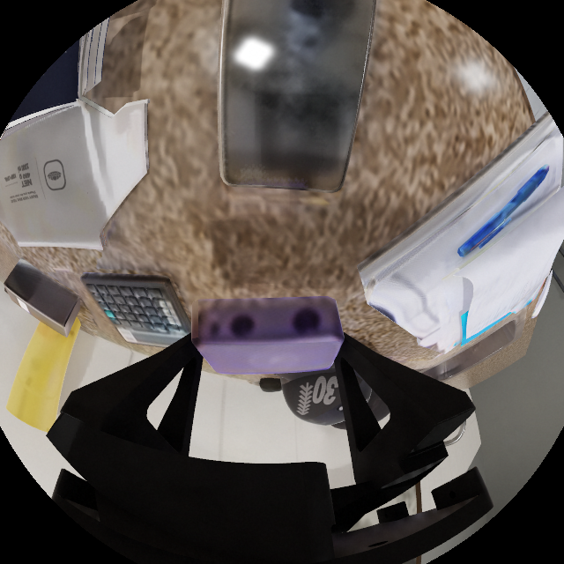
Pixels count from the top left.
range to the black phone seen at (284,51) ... 64 millimeters
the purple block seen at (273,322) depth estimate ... 95 millimeters
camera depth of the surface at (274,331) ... 93 millimeters
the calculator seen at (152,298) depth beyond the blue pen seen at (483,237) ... 72 millimeters
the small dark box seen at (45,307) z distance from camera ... 166 millimeters
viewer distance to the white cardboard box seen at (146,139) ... 99 millimeters
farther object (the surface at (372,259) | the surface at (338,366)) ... The surface at (372,259)
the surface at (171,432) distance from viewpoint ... 73 millimeters
